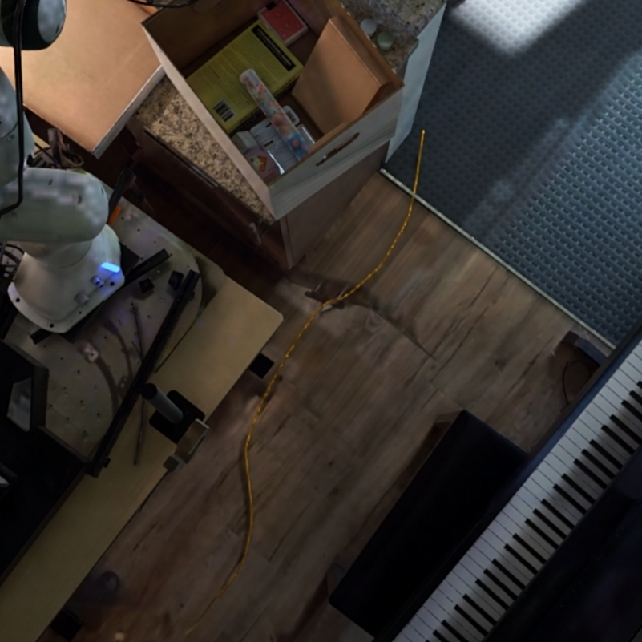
<question>I'm checking: the flat brown parcel at [342, 60] further than 10 ft from the camera? Yes or no?</question>
<answer>no</answer>
<question>Compute the norm of the vector from the flat brown parcel at [342, 60] to the point at [376, 580]. Give it in feet.</question>
<answer>3.9</answer>
<question>Quick one: depth of the point at [288, 405], in feet?</question>
<answer>8.4</answer>
<question>Work out how far the point at [376, 580] is from the camera's viewpoint. Give it in feet.</question>
<answer>6.8</answer>
<question>Okay, the point at [604, 225] versus the point at [56, 579]: which one's closer to the camera?</question>
<answer>point at [56, 579]</answer>
<question>please estimate depth for the point at [292, 412]
Give it in feet.</question>
<answer>8.4</answer>
